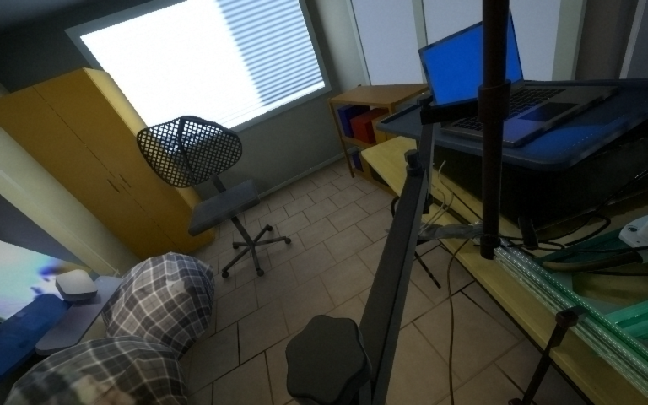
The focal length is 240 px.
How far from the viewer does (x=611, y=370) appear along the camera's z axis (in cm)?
35.4

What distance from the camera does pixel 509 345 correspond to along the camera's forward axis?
40.43 inches

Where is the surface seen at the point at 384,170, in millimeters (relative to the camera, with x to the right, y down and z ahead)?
(266, -143, 1066)

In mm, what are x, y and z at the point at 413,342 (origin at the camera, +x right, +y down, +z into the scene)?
(427, 674, 1160)

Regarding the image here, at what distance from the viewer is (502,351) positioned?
101.8cm

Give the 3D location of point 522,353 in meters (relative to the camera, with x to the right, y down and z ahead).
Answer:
(0.814, 0.617, 0.991)

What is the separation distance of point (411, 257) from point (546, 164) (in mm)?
412

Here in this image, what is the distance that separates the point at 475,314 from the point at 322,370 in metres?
1.381

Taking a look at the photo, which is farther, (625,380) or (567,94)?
(567,94)

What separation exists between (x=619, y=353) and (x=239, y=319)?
1.735 m

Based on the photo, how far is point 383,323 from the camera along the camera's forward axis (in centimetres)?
15.3

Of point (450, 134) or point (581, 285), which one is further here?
point (450, 134)

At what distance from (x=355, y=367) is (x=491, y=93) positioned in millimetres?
429

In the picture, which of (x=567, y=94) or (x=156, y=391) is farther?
(x=156, y=391)

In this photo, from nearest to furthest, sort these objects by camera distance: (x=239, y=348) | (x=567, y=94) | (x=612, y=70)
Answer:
(x=567, y=94) → (x=612, y=70) → (x=239, y=348)

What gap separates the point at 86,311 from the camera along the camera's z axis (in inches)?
49.22

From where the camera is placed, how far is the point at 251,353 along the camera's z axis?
4.588ft

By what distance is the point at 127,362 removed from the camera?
3.130 ft

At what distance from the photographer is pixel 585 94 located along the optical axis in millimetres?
574

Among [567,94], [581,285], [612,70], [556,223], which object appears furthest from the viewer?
[612,70]

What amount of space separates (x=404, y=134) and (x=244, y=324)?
152.3 centimetres

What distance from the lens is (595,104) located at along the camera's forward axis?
1.812 ft

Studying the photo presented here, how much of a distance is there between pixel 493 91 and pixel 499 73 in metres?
0.024
